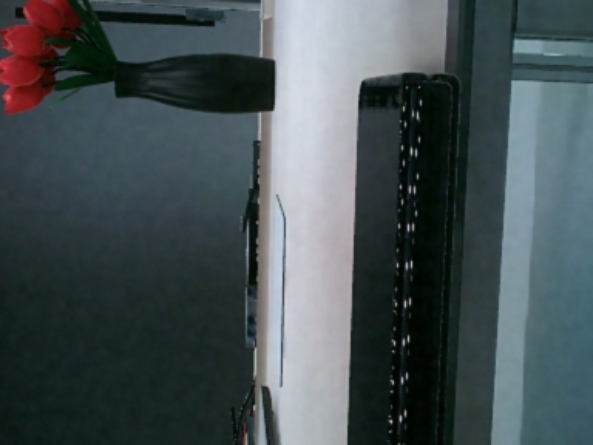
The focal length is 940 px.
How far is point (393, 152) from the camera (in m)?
0.20
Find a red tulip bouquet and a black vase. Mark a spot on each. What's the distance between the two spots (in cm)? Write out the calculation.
Red tulip bouquet: at (60, 17), depth ≈ 113.1 cm
Black vase: at (210, 81), depth ≈ 117.7 cm
Offset across the image ≈ 18.5 cm
Depth offset = 117.7 - 113.1 = 4.6 cm
Total distance = √(offset across the image² + depth offset²) = √(18.5² + 4.6²) = 19.1 cm
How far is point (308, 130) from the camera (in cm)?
61.7
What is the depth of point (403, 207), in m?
0.19
